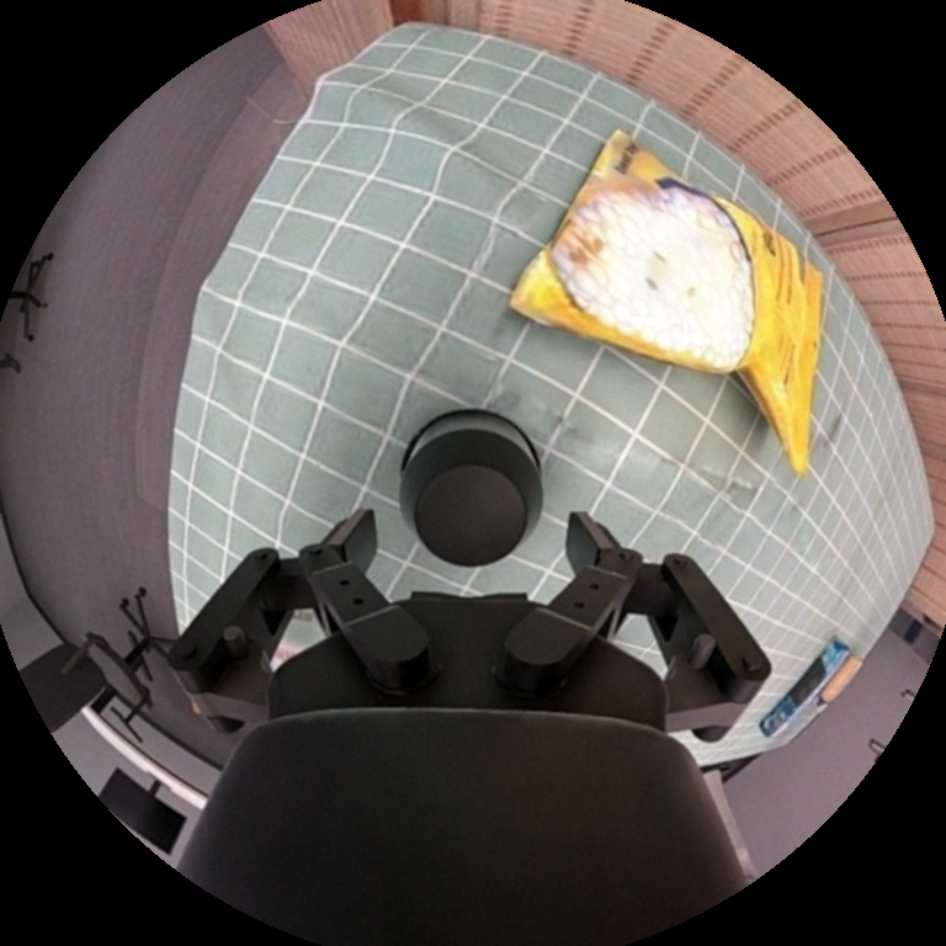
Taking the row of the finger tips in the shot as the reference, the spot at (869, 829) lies below it.
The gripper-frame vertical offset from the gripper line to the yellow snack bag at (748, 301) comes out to 12.2 cm up.
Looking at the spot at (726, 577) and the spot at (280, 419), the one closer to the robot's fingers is the spot at (280, 419).
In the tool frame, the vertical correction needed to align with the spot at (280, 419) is 4.3 cm up.
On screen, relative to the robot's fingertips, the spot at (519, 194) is higher.
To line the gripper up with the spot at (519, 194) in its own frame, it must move 18.8 cm up.
